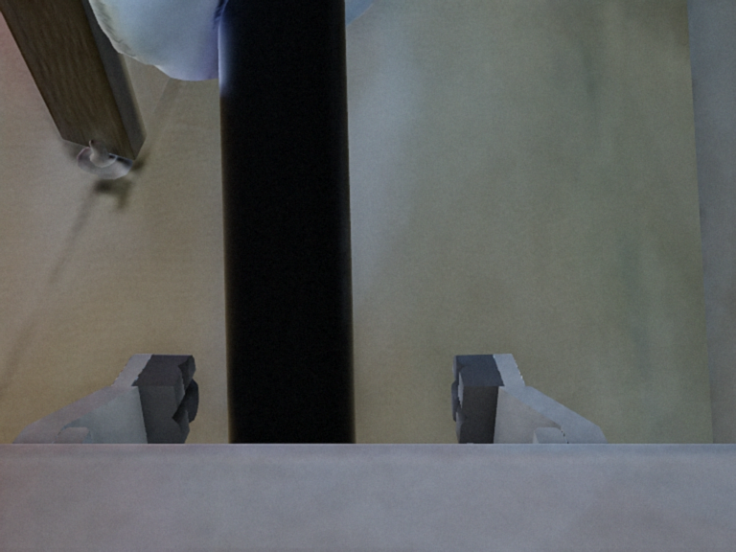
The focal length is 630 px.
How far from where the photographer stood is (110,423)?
0.139 metres

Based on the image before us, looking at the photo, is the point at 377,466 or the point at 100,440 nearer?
the point at 377,466

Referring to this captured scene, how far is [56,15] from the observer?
0.180m

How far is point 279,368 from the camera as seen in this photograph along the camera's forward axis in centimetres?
15.0

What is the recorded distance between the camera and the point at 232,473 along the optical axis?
10.4 centimetres

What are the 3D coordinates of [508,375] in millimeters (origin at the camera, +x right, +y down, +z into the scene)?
(33, 23, 149)

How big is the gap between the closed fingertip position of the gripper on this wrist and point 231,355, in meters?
0.025

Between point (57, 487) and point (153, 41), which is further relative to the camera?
point (153, 41)

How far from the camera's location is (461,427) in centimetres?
14.9

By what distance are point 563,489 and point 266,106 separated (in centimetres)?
10.4

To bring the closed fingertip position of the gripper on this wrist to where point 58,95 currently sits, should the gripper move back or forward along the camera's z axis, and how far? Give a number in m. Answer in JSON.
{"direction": "forward", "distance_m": 0.048}

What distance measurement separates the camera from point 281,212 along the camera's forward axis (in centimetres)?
14.8

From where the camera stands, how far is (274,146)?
0.485 ft

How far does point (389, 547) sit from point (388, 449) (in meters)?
0.022

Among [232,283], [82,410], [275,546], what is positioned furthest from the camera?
[232,283]

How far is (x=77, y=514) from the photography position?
96 millimetres

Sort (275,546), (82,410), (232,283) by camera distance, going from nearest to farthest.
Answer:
(275,546)
(82,410)
(232,283)

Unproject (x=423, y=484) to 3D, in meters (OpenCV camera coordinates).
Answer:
(0.009, 0.034, 0.101)

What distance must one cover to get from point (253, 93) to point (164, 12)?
0.083ft

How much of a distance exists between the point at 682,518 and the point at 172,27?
140 mm

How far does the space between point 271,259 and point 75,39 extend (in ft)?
0.327

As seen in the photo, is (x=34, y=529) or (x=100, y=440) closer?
(x=34, y=529)

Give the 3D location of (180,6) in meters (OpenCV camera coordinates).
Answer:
(-0.041, -0.059, 0.138)

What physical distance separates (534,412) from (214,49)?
0.119m

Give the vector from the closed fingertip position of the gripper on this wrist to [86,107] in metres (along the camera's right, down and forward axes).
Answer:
(-0.085, -0.084, 0.049)

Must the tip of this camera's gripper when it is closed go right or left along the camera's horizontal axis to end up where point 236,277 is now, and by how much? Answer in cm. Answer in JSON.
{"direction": "left", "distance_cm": 2.1}

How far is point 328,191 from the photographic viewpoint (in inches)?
6.02
